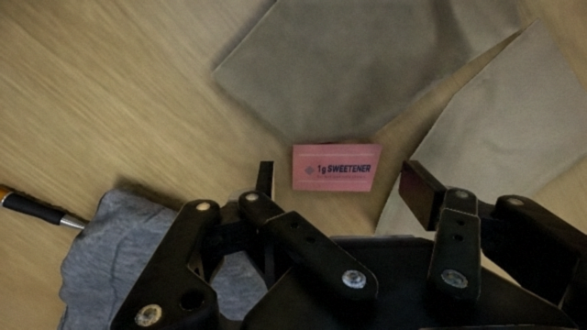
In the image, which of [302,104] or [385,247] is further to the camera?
[302,104]

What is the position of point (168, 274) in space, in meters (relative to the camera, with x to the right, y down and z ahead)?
(-0.034, 0.030, 0.081)

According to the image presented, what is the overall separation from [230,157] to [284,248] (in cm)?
11.9

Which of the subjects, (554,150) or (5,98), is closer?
(5,98)

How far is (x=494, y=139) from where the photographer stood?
0.199 metres

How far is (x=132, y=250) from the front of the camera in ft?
0.584

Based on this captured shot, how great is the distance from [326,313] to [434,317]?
0.086ft

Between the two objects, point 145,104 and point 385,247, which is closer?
point 385,247

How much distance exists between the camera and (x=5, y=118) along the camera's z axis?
184 mm

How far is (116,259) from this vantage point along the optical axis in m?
0.176

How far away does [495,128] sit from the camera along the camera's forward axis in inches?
7.72

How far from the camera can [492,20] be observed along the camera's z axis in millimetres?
162

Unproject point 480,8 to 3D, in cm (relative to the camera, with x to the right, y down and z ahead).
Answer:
(10.0, -8.4, 15.9)

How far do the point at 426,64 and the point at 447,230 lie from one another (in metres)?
0.121

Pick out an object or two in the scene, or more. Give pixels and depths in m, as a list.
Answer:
- pink packet (353, 168): 0.198 m
- orange pen (50, 214): 0.202 m

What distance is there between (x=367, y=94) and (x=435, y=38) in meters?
0.048

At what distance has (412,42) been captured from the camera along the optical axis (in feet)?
0.561

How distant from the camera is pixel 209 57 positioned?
0.570 feet
